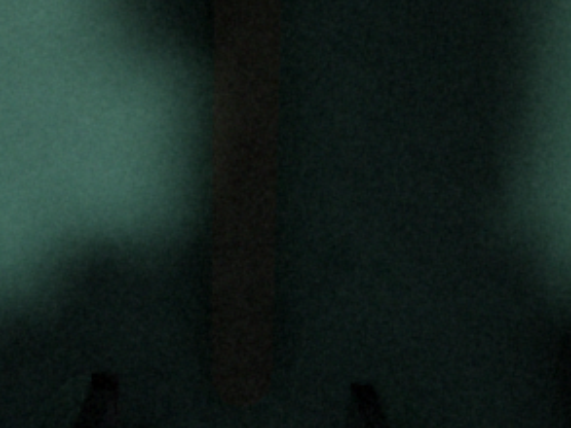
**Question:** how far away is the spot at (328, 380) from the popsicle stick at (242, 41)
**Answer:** 2.2 inches

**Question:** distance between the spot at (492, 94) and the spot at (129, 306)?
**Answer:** 2.6 inches

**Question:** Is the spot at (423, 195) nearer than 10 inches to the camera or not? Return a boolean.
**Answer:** true

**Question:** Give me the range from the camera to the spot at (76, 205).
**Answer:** 5.2 inches

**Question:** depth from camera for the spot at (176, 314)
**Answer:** 5.4 inches

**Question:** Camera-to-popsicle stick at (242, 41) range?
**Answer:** 4.9 inches

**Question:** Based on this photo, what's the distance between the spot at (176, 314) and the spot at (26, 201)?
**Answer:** 1.2 inches

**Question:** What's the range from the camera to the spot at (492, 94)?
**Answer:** 5.2 inches

